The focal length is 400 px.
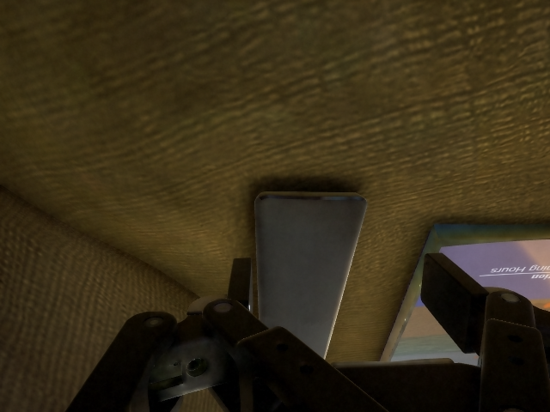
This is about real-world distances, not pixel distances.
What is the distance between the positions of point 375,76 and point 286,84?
0.028 metres

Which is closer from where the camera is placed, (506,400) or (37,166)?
(506,400)

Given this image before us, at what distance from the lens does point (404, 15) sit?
116mm

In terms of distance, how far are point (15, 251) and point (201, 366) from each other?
0.090 meters

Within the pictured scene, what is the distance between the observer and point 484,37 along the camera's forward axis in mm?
120

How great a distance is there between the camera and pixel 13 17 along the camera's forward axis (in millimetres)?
116

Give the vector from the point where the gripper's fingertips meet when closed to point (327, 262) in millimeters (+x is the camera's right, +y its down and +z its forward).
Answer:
(-1, -2, 11)

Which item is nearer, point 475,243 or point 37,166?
point 37,166

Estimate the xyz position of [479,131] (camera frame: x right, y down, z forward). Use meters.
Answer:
(0.072, -0.026, 0.142)

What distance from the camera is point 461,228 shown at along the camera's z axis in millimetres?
185

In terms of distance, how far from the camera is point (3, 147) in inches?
5.86

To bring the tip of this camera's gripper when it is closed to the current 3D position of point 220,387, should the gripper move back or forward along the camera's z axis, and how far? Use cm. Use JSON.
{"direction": "back", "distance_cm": 5.4}

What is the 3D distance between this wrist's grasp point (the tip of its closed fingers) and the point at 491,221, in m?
0.079

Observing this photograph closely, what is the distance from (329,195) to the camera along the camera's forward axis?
15.4cm

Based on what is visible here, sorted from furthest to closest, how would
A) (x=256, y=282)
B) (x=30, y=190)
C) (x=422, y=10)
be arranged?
(x=256, y=282) > (x=30, y=190) > (x=422, y=10)

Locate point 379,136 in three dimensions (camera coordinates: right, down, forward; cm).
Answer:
(3.7, -2.5, 14.0)

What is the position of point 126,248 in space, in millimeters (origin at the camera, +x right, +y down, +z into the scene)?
(-76, 22, 205)

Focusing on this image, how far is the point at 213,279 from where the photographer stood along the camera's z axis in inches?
8.85

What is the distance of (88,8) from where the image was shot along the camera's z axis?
0.111 m

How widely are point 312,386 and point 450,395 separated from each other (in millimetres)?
30

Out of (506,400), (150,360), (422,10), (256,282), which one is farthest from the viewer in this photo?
(256,282)

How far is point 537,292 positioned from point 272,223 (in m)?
0.153

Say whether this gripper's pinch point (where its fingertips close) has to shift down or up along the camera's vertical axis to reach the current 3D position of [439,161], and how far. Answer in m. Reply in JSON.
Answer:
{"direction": "up", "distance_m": 0.044}

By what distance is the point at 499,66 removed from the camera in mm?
125

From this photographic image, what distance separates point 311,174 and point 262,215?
0.025m

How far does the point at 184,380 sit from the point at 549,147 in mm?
151

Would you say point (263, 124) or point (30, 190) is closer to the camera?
point (263, 124)
